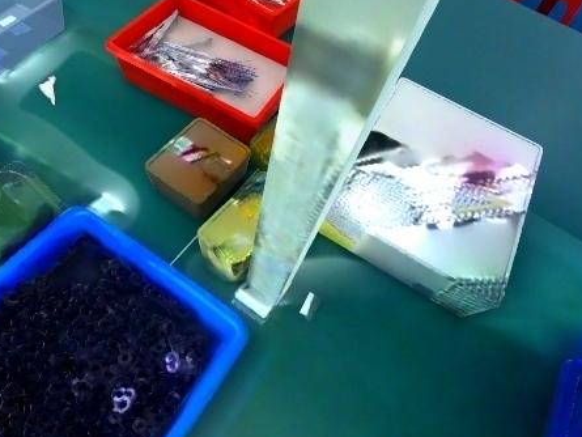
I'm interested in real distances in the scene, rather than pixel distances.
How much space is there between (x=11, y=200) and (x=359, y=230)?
1.061ft

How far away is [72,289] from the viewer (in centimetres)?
33.4

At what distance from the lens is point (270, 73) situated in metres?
0.492

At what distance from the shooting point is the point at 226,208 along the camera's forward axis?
1.191ft

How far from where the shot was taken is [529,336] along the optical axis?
413 millimetres

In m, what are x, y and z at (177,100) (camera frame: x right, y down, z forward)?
(-0.143, -0.149, 0.461)

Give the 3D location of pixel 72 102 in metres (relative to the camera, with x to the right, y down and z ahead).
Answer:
(-0.272, -0.144, 0.453)

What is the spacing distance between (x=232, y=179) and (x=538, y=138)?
0.453m

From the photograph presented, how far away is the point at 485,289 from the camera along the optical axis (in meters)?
0.364

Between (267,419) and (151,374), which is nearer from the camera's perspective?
(151,374)

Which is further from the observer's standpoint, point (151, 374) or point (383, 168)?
point (383, 168)

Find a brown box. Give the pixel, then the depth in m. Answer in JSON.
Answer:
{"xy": [200, 179], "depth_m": 0.383}

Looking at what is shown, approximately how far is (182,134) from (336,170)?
279 mm

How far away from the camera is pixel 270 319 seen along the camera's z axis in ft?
1.229

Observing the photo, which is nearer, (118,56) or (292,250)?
(292,250)

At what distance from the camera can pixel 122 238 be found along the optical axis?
34.8 centimetres

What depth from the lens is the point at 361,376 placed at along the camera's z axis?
1.199 ft

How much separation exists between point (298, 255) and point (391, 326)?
0.599 ft

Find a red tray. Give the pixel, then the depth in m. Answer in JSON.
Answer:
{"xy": [217, 115], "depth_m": 0.446}
